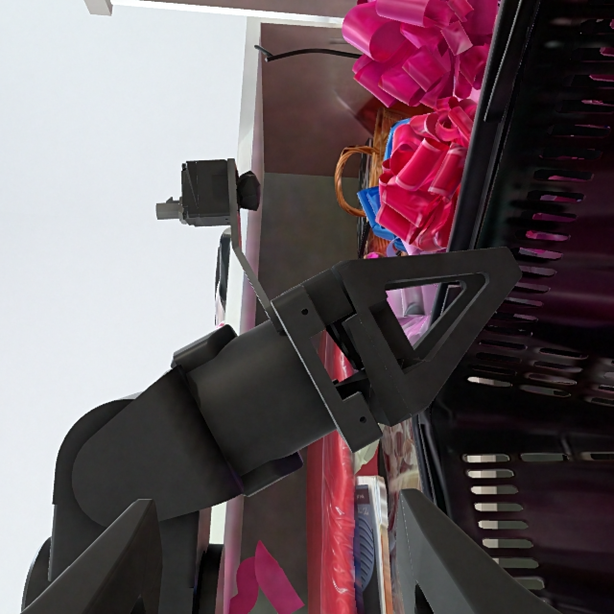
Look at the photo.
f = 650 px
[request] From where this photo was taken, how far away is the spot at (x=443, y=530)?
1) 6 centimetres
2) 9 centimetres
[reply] 2
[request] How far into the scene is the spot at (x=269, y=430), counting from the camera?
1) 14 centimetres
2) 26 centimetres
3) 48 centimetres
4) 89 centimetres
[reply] 2
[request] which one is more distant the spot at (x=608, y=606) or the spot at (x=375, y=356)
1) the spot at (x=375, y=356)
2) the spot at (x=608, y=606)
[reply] 2
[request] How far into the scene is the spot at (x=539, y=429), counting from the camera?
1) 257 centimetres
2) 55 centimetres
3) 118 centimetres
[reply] 2
